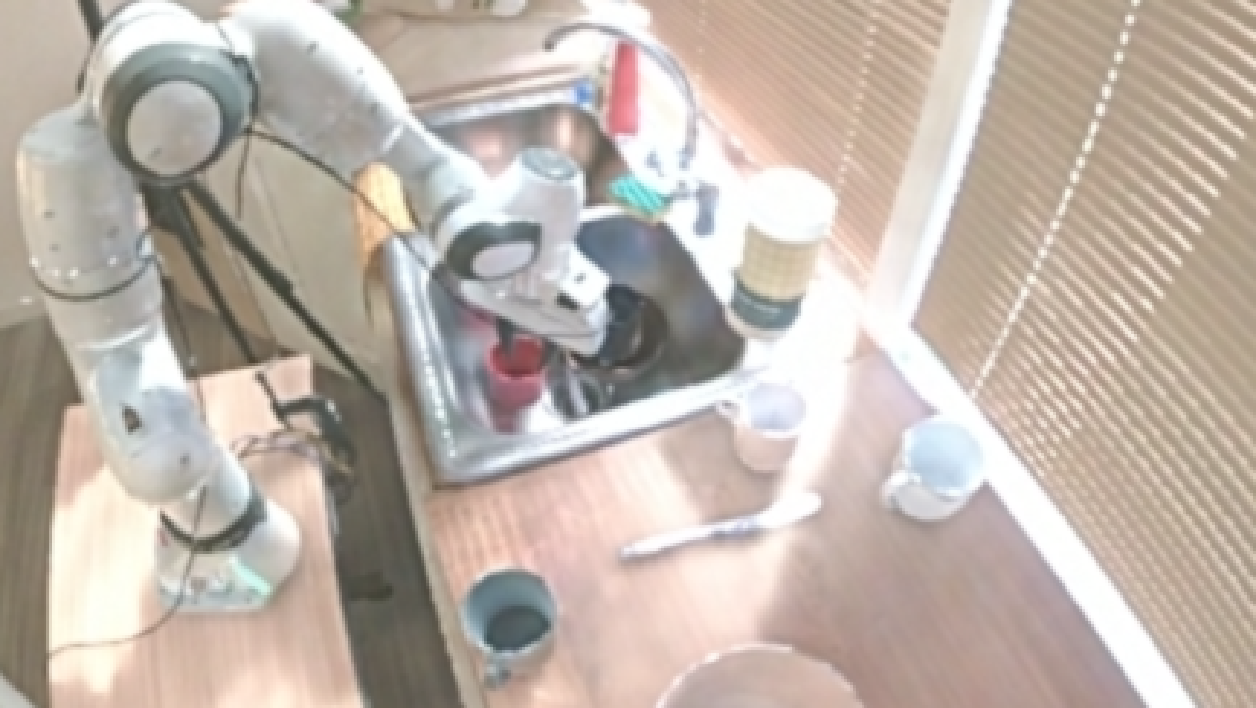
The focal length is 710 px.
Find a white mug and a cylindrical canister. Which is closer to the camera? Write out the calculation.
White mug: at (944, 457), depth ≈ 76.5 cm
Cylindrical canister: at (770, 288), depth ≈ 87.4 cm
Compare the depths: 76.5 < 87.4
Closer: white mug
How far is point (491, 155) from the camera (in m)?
1.42
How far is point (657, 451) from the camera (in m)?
0.82
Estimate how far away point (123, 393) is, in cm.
53.8
